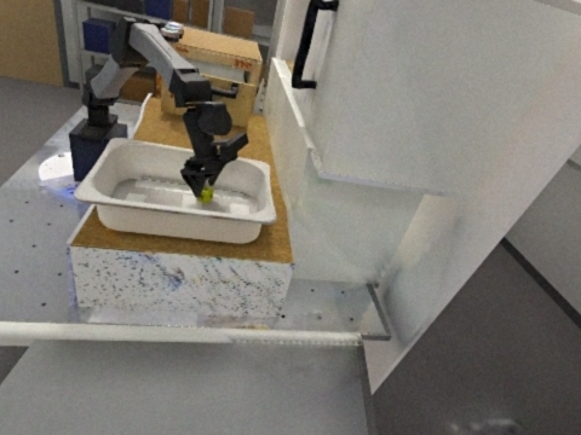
Measured from the camera, is point (x=470, y=344) farther than point (x=155, y=363)? (yes/no)
Answer: yes
Measured from the camera, is point (x=349, y=425) farther than point (x=385, y=422)? (yes/no)
Answer: no
Measured from the camera, is point (x=84, y=390) farther than point (x=363, y=373)? (yes/no)
Answer: no
Depth estimate for point (x=362, y=352), please. Measure in centimeters. Round it. Leave out the unit.
Answer: 92
